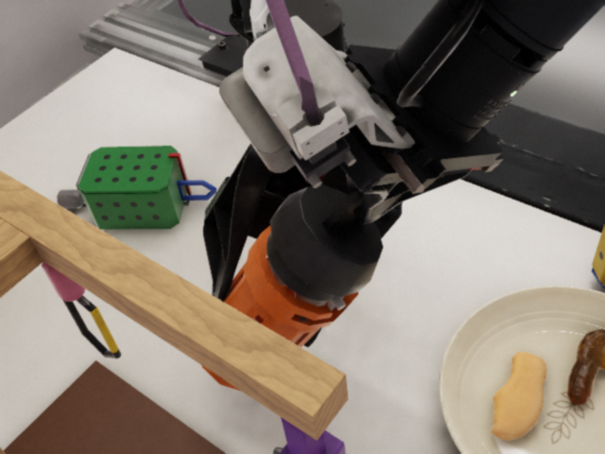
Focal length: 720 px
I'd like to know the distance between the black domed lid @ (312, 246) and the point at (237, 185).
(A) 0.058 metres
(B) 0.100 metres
B

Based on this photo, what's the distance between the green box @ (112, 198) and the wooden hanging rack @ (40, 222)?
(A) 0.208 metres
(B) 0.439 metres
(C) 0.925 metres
B

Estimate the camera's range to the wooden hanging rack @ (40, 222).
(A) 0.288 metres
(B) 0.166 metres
A

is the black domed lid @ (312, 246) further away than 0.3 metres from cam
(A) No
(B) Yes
B

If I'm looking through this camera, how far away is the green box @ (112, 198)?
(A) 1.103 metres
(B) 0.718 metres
B

